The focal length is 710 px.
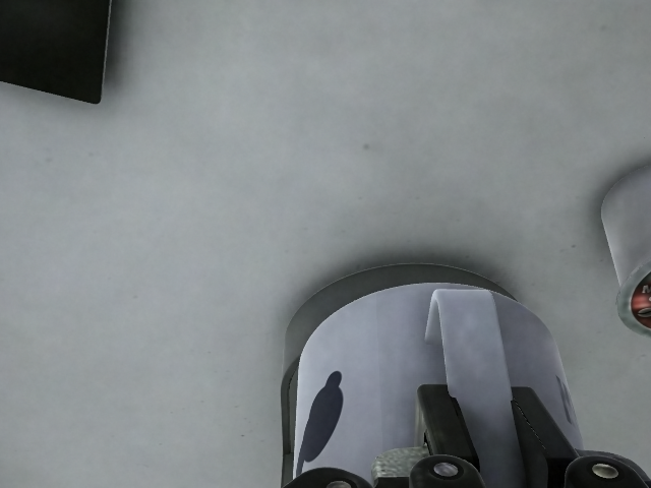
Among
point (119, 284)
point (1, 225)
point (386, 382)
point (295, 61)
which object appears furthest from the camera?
point (119, 284)

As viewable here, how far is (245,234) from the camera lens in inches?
10.72

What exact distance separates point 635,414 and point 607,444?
3.0 cm

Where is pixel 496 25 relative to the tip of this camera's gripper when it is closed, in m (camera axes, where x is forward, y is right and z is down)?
(0.046, 0.017, -0.106)

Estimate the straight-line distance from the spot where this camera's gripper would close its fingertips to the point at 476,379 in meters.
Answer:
0.015

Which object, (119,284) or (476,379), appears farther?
(119,284)

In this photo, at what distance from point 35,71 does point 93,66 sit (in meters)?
0.017

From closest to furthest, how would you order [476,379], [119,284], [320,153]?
[476,379] < [320,153] < [119,284]

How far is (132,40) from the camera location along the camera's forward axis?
21.5 cm

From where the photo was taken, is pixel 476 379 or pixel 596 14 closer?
pixel 476 379

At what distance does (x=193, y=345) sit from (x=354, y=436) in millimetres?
148

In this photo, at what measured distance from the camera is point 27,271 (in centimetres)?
28.7

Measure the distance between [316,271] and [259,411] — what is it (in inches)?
4.19

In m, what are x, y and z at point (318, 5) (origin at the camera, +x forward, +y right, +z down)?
(0.208, -0.002, -0.069)

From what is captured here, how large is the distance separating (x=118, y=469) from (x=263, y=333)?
0.495ft

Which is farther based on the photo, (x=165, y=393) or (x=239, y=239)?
(x=165, y=393)

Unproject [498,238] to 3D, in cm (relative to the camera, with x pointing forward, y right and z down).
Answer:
(27.4, 6.6, -0.2)

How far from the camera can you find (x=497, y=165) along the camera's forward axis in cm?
24.9

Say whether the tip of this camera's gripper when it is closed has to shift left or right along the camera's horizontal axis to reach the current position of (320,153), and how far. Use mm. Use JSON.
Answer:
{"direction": "left", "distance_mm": 35}

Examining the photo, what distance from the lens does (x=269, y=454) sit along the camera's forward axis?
38.9cm

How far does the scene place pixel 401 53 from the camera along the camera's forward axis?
8.60 inches

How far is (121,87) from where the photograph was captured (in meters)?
0.227

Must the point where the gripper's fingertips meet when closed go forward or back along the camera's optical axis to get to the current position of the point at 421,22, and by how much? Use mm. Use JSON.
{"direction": "forward", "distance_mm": 45}

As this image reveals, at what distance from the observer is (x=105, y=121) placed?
0.775 ft

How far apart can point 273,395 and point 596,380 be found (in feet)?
0.508

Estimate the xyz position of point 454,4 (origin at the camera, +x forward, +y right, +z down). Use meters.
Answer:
(0.207, 0.037, -0.069)

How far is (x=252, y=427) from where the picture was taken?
1.212ft
